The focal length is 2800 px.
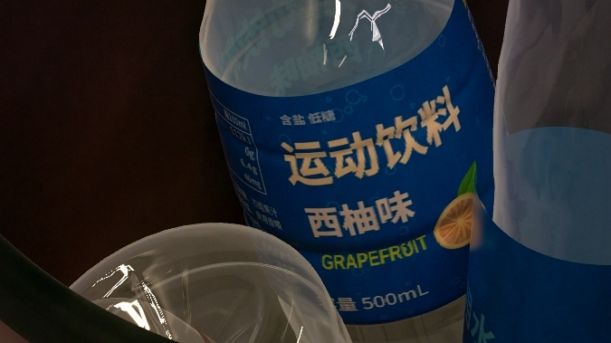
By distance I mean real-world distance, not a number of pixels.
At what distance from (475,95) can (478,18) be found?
43mm

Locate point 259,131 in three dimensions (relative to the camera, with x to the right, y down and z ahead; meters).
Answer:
(-0.010, -0.009, 0.617)

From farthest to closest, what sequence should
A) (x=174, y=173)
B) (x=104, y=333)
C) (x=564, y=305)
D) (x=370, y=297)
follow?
(x=174, y=173)
(x=370, y=297)
(x=564, y=305)
(x=104, y=333)

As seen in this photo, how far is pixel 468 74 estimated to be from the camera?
24.48 inches

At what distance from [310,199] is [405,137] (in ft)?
0.086

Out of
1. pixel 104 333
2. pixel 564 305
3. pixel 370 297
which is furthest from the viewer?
pixel 370 297

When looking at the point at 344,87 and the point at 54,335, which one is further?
the point at 344,87

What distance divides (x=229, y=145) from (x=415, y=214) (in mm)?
45

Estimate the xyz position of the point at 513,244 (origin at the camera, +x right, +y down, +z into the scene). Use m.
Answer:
(0.044, 0.016, 0.598)

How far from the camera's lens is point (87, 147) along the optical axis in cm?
66.2

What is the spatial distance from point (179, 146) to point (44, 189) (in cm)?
4.2

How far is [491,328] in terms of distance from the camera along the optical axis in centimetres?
61.2

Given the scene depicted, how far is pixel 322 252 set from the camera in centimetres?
63.3

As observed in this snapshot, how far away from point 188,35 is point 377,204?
0.072 metres

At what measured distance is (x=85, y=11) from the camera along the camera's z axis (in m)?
0.635

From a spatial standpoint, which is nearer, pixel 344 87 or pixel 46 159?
pixel 344 87

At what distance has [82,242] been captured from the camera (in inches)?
26.76

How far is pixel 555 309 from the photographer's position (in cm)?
59.7

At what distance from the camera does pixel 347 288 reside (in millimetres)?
635

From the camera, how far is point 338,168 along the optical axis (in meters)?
0.614

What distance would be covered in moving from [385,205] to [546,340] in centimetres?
4.8

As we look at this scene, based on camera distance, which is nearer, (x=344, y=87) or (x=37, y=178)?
(x=344, y=87)

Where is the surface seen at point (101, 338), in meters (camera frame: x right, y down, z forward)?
(-0.035, 0.029, 0.487)
